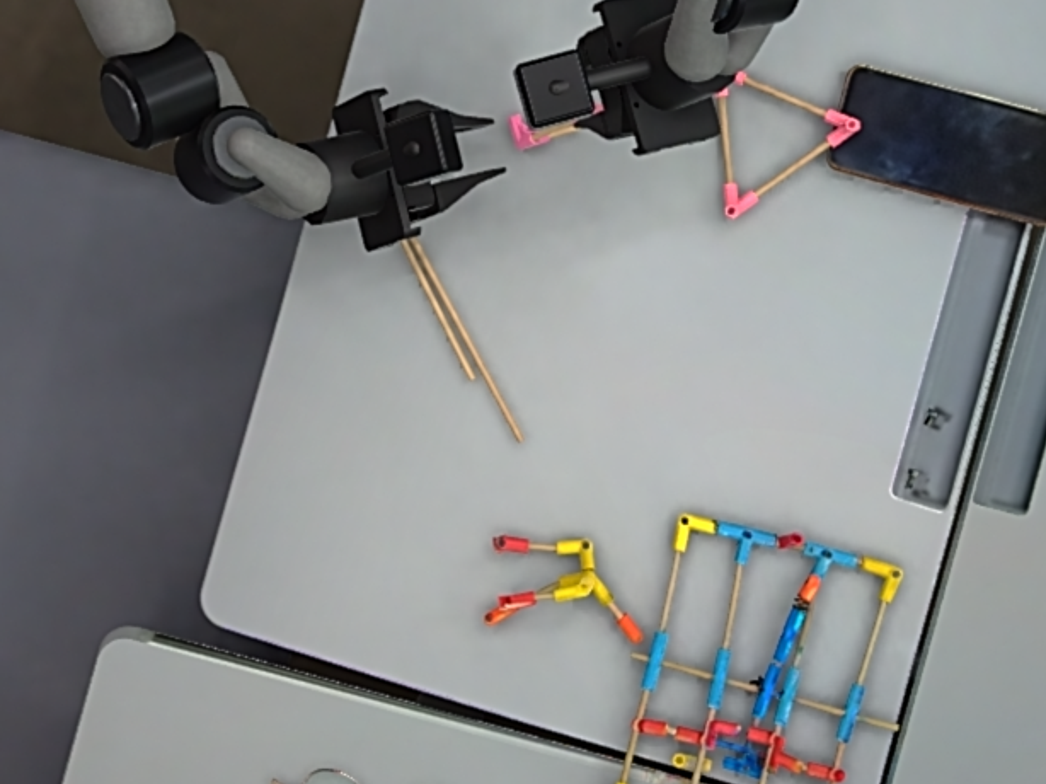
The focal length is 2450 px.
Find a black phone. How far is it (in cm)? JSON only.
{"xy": [970, 135], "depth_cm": 171.1}
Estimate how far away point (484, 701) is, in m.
1.738
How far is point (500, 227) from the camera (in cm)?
174.1
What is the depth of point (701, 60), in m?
1.501
